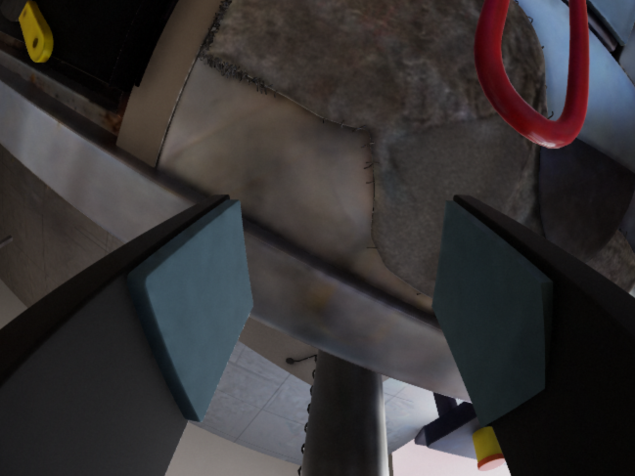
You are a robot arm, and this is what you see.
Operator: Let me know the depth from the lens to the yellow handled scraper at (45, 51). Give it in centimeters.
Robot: 17.0 centimeters.
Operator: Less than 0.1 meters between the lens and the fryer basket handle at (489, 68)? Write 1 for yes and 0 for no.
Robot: 1
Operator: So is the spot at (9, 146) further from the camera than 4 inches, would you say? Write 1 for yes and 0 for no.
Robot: 1
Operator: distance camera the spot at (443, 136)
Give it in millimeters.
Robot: 184 millimeters.
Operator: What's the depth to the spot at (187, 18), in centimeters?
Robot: 17.2 centimeters.
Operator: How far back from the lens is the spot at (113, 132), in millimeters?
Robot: 232 millimeters.
